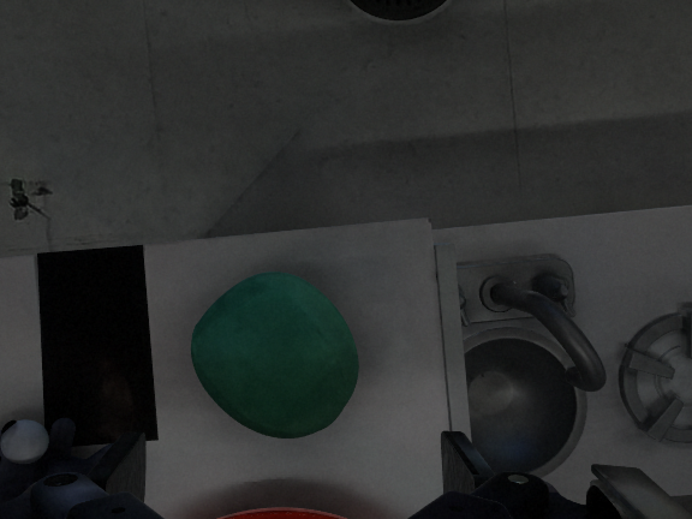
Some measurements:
Prompt: If I'm looking through this camera, how far away is the point at column 23, row 156? Use millimetres. Tell me briefly.
Response: Maybe 1070 millimetres.

Prompt: depth check: the point at column 356, row 491 vs the green rounded toy at pixel column 267, row 320, which is farther
Tell me briefly.
Response: The point at column 356, row 491.

Prompt: Do you think the point at column 90, row 385 or the point at column 330, row 192 is closer to the camera? Tell me briefly.
Response: That's the point at column 90, row 385.

Prompt: how far is it the green rounded toy at pixel column 267, row 320 to the point at column 640, row 177
Use millimetres. Tell me briefly.
Response: Somewhere around 1061 millimetres.

Prompt: Depth reading at the point at column 460, row 204? Use millimetres. Tell me briefly.
Response: 1123 millimetres.

